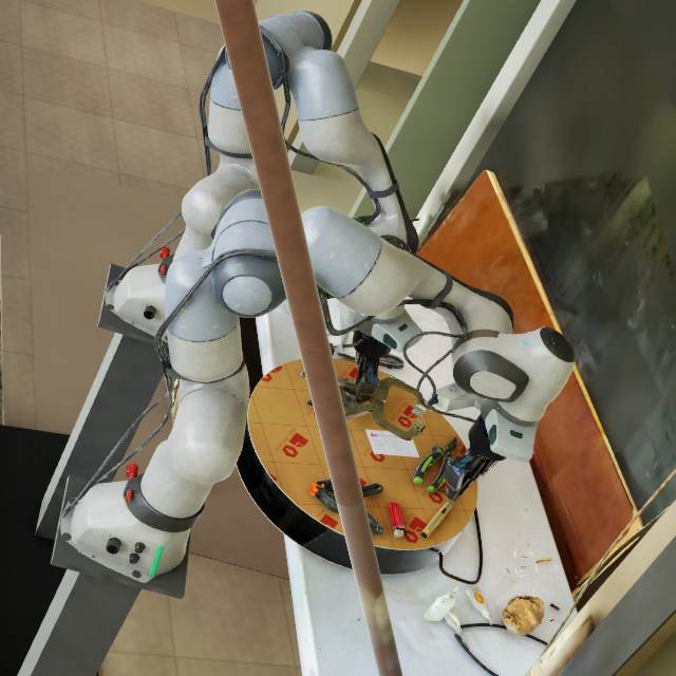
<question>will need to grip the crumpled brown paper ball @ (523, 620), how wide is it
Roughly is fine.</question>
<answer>Looks like 8 cm.</answer>
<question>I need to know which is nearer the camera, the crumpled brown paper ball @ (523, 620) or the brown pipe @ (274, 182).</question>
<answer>Pretty sure it's the brown pipe.</answer>
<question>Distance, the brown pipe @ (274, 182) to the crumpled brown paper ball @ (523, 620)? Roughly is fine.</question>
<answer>Straight line: 132 cm.</answer>
